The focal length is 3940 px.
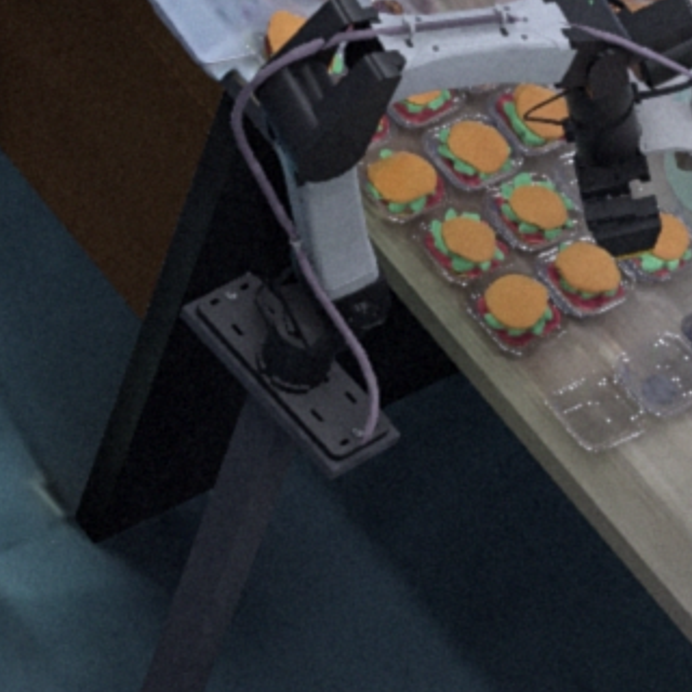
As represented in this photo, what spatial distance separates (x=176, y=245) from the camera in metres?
3.880

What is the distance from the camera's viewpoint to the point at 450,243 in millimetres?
3569

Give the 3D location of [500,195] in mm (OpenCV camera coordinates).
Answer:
(143, -139, 3637)

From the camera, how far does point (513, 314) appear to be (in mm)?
3534

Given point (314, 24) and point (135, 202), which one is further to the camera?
point (135, 202)

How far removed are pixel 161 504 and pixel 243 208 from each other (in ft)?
1.668

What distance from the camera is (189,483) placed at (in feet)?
13.913

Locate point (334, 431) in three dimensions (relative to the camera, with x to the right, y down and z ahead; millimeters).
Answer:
(-10, 74, 3429)

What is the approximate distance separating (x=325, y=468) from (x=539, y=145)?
459 millimetres

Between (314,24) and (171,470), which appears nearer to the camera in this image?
(314,24)

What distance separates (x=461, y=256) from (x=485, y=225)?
4.9 centimetres

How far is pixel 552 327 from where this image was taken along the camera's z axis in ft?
11.658

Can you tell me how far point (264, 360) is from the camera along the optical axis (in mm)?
3444

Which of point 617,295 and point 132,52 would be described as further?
point 132,52

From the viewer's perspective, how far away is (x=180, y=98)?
4.178 m

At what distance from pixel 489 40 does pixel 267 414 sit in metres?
0.482

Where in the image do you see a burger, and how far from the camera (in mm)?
(509, 305), 3539 mm

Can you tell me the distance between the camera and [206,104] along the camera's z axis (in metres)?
4.143

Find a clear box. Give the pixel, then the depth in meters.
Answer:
(680, 386), 3.572 meters
